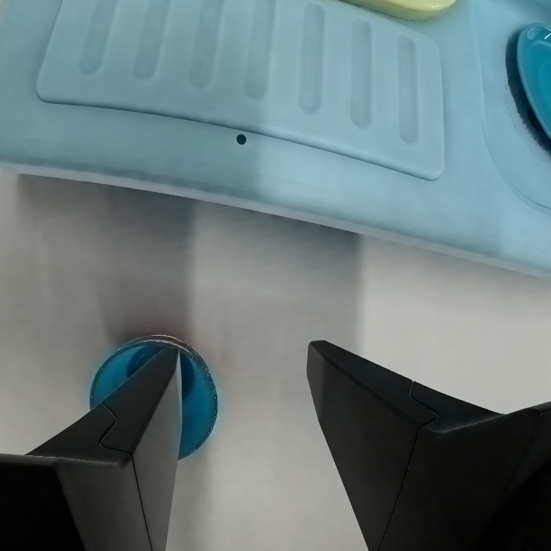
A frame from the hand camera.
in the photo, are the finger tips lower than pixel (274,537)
No.
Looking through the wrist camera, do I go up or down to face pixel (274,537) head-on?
It has to go down to point at pixel (274,537).
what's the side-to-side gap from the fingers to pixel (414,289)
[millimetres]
Looks like 105 mm right.
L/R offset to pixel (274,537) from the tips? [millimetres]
26 mm right, more or less.
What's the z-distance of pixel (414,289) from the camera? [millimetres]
Close to 213 mm.
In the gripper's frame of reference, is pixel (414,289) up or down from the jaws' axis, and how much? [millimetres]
The up/down offset of pixel (414,289) from the tool axis, in the end effector's frame, is 18 mm down.
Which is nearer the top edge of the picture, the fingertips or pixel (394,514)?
The fingertips are nearer the top of the picture than pixel (394,514).
